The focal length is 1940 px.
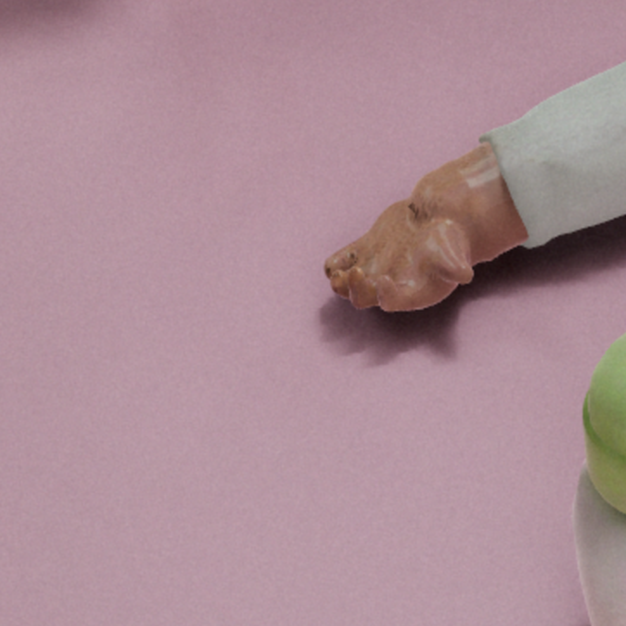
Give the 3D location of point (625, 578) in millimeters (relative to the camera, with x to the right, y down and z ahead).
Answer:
(73, 62, 450)

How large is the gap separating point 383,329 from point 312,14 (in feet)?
0.593

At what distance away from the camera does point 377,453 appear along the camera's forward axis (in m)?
0.563

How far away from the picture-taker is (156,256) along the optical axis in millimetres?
651

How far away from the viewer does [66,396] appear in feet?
2.000

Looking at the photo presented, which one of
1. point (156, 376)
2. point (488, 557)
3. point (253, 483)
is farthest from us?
point (156, 376)

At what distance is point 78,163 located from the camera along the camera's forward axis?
699mm

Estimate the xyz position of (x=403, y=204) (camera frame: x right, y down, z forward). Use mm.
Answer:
(28, -34, 607)

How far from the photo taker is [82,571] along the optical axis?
55.4 cm

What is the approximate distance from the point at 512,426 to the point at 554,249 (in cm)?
7.6

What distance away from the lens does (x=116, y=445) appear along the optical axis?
23.19 inches

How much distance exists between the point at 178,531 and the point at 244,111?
0.198 metres

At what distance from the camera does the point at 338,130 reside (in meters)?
0.681

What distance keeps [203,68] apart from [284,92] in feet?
0.129

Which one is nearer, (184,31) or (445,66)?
(445,66)

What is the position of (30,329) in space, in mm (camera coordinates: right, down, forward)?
(-92, 5, 637)

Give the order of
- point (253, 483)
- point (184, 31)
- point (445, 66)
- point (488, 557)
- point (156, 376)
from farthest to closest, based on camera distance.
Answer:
1. point (184, 31)
2. point (445, 66)
3. point (156, 376)
4. point (253, 483)
5. point (488, 557)

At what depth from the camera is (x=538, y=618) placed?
0.507 metres

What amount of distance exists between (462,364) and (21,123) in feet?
0.738

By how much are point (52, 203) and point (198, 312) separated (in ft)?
0.291

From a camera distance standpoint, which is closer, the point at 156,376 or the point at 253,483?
the point at 253,483

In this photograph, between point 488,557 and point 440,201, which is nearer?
point 488,557

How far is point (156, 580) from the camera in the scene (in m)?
0.546
